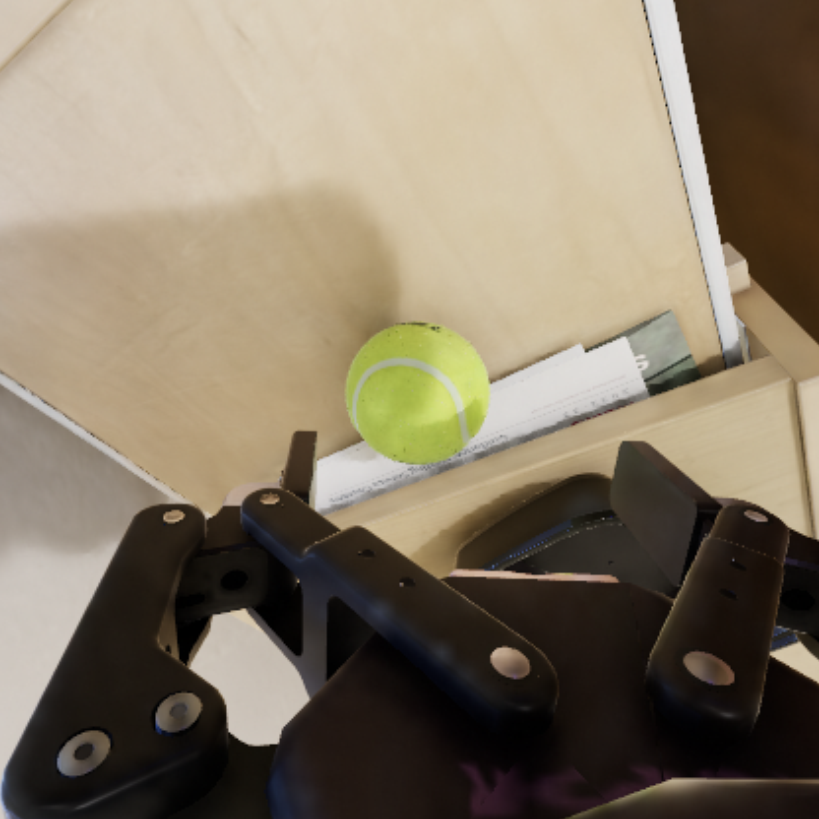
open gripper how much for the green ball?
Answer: Somewhere near 64 mm.
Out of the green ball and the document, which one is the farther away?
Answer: That's the document.
